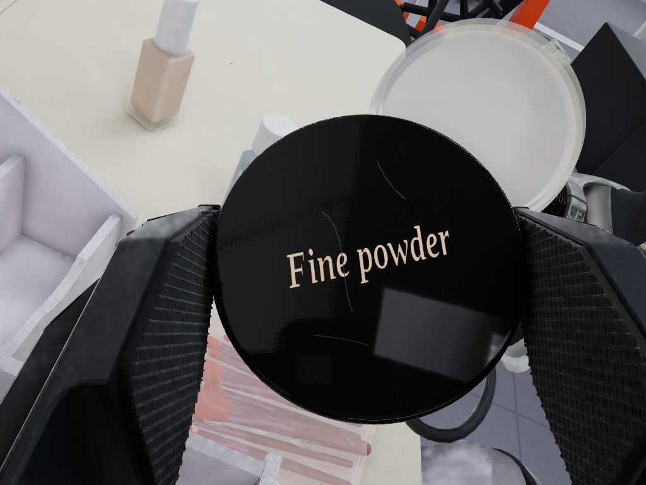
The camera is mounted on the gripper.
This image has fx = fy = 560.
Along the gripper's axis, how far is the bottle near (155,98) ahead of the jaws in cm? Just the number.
31.5
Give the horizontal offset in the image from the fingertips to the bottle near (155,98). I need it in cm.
left: 13.4
